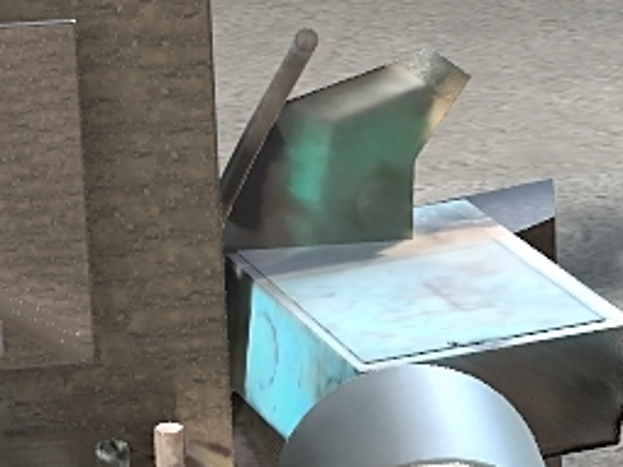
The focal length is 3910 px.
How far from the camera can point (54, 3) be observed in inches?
148.15

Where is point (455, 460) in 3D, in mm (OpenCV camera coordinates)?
(147, 232, 3996)

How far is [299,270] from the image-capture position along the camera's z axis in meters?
5.94

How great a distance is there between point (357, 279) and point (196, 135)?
2084mm

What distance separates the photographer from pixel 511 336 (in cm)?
562.4

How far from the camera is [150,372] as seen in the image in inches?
153.12

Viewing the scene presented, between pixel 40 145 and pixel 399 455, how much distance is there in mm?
524

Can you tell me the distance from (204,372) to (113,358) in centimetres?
9.2

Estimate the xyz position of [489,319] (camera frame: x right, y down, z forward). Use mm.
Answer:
(259, 124, 5696)

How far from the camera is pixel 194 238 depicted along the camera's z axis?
12.628 ft

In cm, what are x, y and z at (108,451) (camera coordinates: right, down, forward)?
(-19.8, 21.2, 380.8)

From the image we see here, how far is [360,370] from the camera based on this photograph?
18.152ft

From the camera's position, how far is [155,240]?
384.7 centimetres

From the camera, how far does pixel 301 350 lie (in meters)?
5.74

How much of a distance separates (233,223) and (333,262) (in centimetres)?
18.1

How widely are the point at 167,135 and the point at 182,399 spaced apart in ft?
0.90

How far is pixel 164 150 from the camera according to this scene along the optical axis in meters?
3.82
